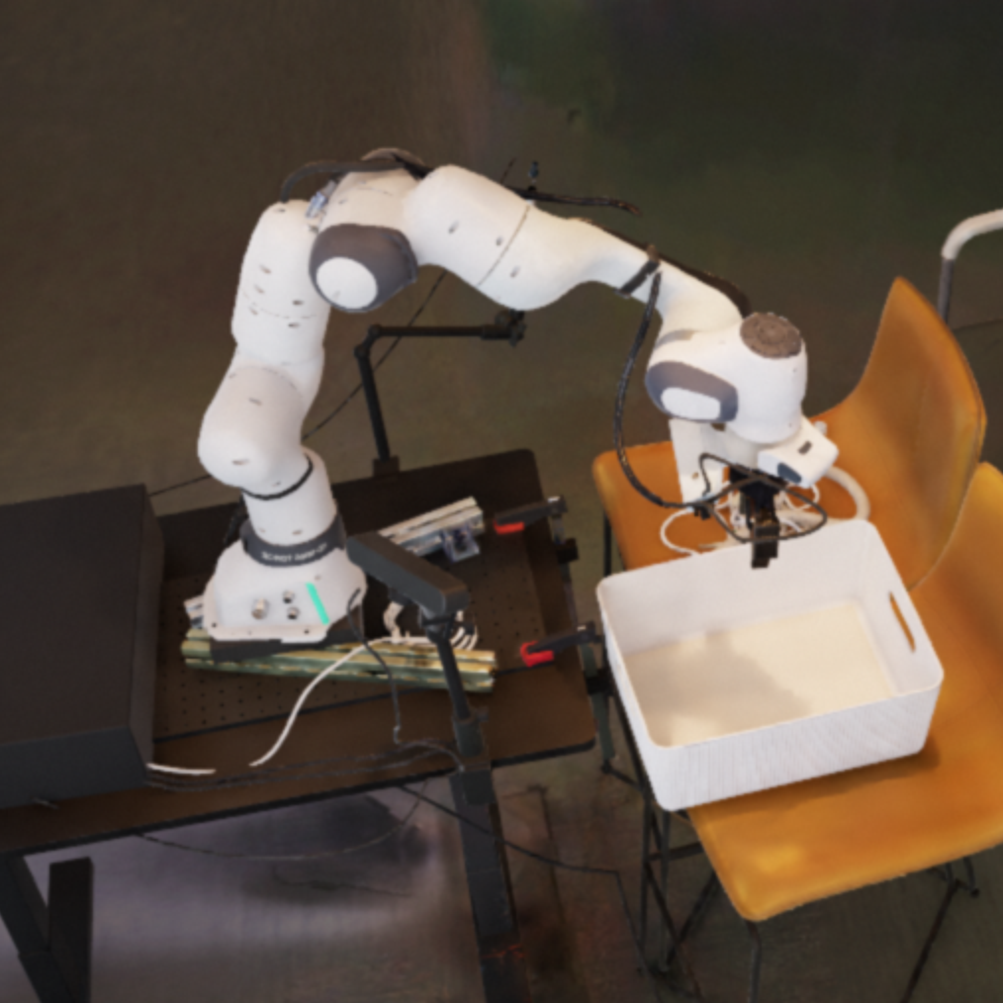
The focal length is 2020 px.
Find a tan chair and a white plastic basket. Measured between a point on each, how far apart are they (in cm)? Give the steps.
Tan chair: pixel (827, 839), depth ≈ 252.6 cm
White plastic basket: pixel (713, 657), depth ≈ 275.0 cm
Difference in the image plane ≈ 25.2 cm
Depth difference = 275.0 − 252.6 = 22.4 cm
Distance = √(difference in the image plane² + depth difference²) = √(25.2² + 22.4²) = 33.7 cm
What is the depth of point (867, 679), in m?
2.705
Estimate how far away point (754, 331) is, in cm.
221.8
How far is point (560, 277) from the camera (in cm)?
221.7
